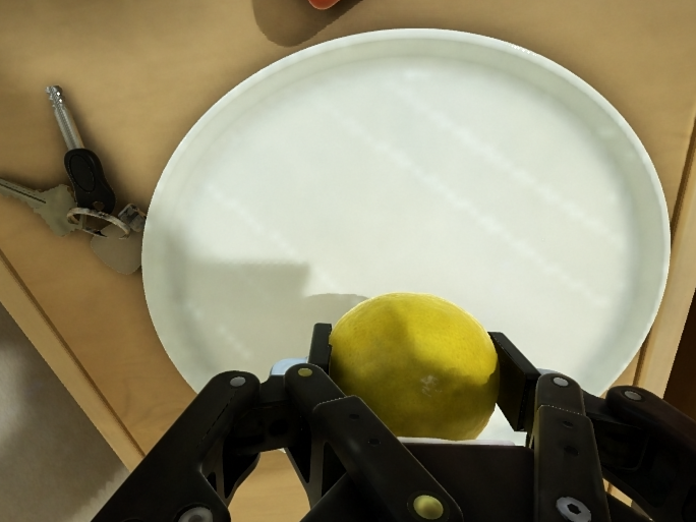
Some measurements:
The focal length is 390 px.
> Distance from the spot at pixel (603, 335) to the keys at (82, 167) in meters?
About 0.282 metres
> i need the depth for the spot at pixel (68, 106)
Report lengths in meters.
About 0.183 metres
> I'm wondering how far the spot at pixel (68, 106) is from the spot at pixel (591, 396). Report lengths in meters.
About 0.242 metres
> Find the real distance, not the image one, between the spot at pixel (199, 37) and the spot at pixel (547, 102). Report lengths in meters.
About 0.147 metres
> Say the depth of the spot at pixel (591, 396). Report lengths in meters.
About 0.119 metres
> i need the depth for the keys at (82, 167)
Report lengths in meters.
About 0.184 metres
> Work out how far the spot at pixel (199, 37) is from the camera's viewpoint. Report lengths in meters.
About 0.166 metres
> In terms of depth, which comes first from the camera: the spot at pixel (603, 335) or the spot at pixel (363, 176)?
The spot at pixel (363, 176)
